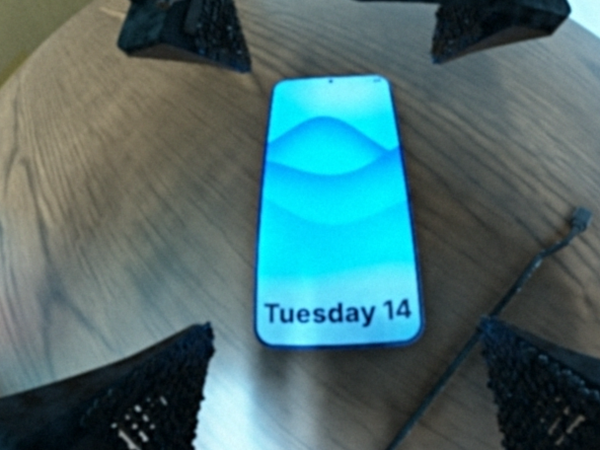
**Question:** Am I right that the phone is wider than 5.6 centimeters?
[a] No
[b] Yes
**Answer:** [b] Yes

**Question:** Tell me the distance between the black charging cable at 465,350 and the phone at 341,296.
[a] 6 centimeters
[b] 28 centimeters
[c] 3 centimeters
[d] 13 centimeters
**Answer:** [a] 6 centimeters

